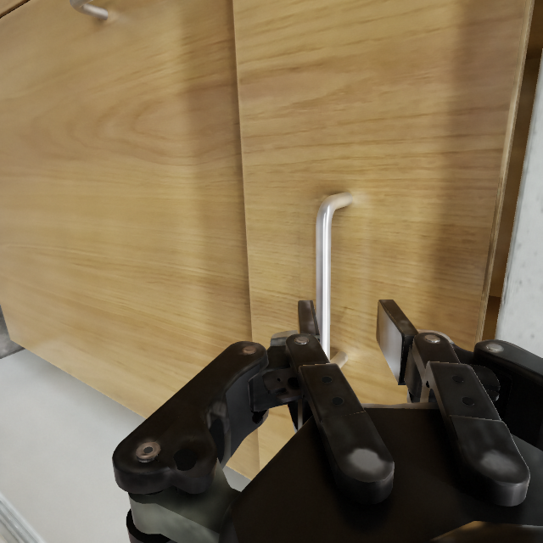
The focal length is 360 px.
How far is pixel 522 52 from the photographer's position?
0.147 meters

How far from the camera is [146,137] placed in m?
0.307

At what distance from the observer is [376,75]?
0.591 feet

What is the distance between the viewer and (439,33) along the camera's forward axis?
0.528 feet

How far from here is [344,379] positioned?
3.85 inches

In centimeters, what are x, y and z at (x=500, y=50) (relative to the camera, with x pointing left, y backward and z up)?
(-9.5, -15.1, 9.2)

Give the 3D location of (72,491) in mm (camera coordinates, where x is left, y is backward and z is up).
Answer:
(240, -439, -265)

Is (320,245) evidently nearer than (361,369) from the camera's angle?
Yes

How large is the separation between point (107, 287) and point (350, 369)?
298 mm

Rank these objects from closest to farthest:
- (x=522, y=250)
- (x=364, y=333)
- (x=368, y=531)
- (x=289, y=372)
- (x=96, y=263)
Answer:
(x=368, y=531)
(x=289, y=372)
(x=522, y=250)
(x=364, y=333)
(x=96, y=263)

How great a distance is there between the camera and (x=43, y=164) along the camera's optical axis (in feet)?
1.374

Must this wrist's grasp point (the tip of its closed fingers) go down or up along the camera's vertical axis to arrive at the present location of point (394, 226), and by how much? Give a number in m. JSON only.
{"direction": "up", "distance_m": 0.047}

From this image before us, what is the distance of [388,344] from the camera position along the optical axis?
15.3 centimetres

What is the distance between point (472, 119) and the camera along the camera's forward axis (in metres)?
0.163

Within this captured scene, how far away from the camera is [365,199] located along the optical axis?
20.0 centimetres

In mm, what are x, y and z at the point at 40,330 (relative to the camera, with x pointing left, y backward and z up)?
(358, -565, -91)

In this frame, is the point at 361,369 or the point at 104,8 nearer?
the point at 361,369

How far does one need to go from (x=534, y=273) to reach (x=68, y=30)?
40.6 centimetres

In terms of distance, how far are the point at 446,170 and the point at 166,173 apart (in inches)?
8.58

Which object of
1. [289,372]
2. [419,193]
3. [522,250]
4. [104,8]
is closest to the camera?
[289,372]

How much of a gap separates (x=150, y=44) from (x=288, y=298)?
21.8 centimetres

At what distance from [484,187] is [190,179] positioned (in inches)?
8.14

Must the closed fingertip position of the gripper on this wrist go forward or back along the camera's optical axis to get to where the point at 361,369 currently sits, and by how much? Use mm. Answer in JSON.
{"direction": "forward", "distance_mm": 58}

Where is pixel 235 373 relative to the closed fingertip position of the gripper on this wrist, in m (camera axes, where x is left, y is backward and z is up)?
(0.045, 0.064, -0.008)

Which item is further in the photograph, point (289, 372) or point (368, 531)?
point (289, 372)

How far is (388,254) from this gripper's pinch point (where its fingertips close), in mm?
52
